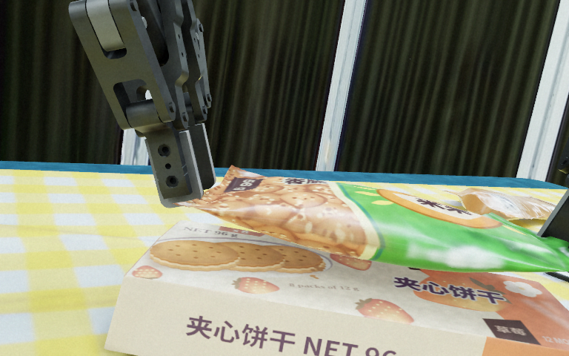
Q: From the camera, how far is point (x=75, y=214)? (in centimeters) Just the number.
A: 41.3
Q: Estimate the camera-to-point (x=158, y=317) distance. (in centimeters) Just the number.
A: 23.5
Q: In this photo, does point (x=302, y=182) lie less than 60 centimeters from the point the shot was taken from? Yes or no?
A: yes
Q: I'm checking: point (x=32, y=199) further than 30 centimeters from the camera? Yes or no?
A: yes
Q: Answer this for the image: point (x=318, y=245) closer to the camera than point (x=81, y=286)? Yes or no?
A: yes
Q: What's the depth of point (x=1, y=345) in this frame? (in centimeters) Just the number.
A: 23.4
